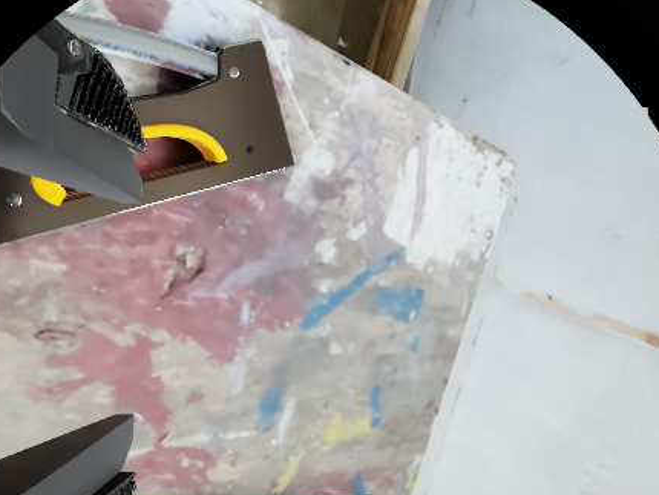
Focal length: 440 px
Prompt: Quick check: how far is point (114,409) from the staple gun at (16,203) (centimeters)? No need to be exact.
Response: roughly 14 centimeters

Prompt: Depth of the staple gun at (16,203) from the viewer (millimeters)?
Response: Around 208 millimeters.

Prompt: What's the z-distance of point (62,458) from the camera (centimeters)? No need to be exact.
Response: Looks like 12 centimeters.

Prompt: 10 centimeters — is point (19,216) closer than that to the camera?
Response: no

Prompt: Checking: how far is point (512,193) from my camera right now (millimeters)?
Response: I'd say 902 millimeters.

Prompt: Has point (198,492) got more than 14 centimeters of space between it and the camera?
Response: yes

